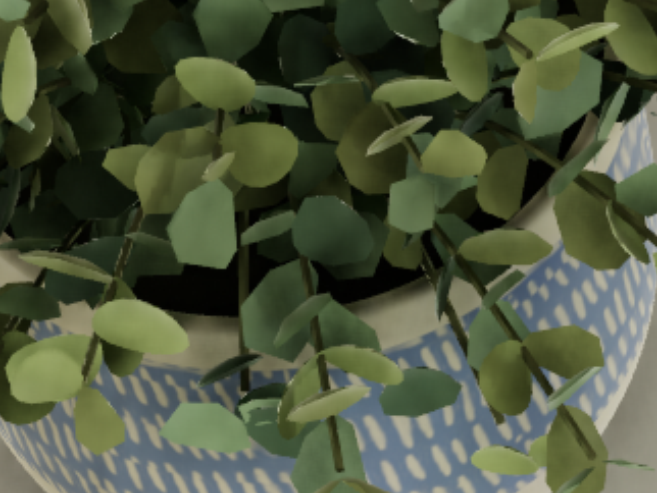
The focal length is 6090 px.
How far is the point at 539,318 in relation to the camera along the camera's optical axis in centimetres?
118.7

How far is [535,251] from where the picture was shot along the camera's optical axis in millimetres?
1132

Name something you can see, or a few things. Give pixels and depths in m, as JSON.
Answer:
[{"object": "potted plant", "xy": [229, 233], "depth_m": 1.072}]

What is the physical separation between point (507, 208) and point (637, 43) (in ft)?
0.15

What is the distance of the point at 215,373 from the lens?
44.91 inches

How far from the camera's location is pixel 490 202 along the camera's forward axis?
1.12m

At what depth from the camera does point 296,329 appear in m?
1.10

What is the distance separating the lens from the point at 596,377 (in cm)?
122.0

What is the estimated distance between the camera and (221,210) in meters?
1.07

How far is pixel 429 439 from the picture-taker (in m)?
1.19

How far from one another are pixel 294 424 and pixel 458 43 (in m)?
0.08

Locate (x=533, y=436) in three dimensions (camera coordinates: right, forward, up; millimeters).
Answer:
(41, 1212, -38)

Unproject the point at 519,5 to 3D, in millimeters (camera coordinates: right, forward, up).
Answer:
(33, 1071, 42)
